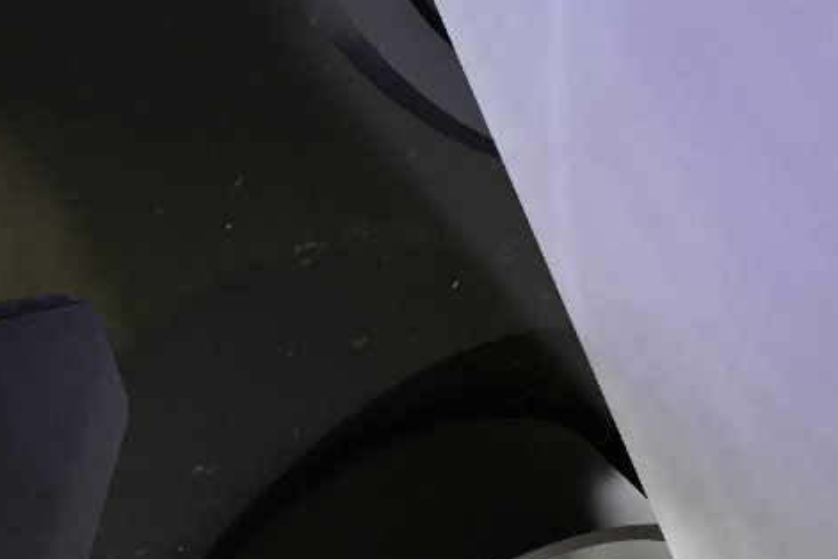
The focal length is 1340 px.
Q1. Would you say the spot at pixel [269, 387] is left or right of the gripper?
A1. Left

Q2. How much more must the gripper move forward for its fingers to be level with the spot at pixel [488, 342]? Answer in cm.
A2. 10.7 cm

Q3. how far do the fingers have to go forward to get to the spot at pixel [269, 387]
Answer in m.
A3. 0.085 m

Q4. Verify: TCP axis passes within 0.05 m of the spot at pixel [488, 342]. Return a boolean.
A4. False

